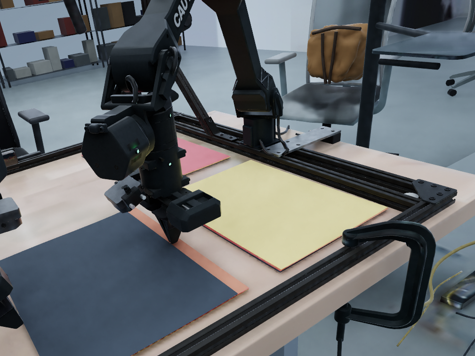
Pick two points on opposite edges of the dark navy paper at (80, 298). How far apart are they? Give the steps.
True size ≈ 22.8 cm
Opposite edges: (26, 330), (173, 245)
Size in pixels = √((173 − 26)² + (330 − 245)²) = 170 px
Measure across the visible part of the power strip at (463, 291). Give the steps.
True size ≈ 8.5 cm
Opposite edges: (457, 283), (471, 302)
Size in pixels = √((471 − 457)² + (302 − 283)²) = 24 px
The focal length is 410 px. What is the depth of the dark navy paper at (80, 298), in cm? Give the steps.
Distance from the camera = focal length × true size / size in pixels = 410 × 22.8 / 170 = 55.0 cm
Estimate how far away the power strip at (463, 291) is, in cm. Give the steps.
Distance from the camera = focal length × true size / size in pixels = 410 × 8.5 / 24 = 145.2 cm
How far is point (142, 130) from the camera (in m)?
0.46
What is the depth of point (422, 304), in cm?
53.6
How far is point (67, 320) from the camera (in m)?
0.49
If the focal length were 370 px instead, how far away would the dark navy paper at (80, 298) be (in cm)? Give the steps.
Distance from the camera = focal length × true size / size in pixels = 370 × 22.8 / 170 = 49.6 cm
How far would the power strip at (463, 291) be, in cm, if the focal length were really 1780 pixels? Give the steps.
Distance from the camera = focal length × true size / size in pixels = 1780 × 8.5 / 24 = 630.4 cm
